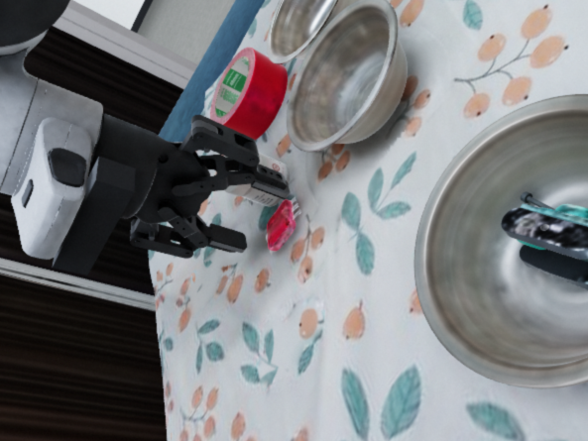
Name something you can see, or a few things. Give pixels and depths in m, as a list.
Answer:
- small pinkish-red block (278,236): 0.483 m
- steel bowl (326,111): 0.474 m

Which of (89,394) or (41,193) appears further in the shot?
(89,394)

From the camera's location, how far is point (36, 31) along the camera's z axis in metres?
0.29

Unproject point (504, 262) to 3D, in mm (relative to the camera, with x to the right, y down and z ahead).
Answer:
(117, 23, 286)

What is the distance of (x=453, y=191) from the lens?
0.932 ft

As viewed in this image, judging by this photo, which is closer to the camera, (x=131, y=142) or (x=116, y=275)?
(x=131, y=142)

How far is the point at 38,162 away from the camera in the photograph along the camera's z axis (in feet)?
1.11

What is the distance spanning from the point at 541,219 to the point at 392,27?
0.20 meters

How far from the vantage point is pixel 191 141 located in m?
0.41

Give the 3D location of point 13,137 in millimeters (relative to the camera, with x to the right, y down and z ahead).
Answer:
(-185, -55, 341)

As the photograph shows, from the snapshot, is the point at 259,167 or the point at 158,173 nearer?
the point at 158,173

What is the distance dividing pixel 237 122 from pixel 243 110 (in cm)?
1.8

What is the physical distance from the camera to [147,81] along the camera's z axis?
1.48 meters

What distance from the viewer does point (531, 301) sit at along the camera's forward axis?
0.27 meters

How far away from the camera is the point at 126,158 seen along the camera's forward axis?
15.14 inches

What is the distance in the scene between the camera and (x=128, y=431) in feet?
2.18

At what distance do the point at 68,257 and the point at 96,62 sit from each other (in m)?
1.18

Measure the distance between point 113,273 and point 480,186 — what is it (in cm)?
93.4
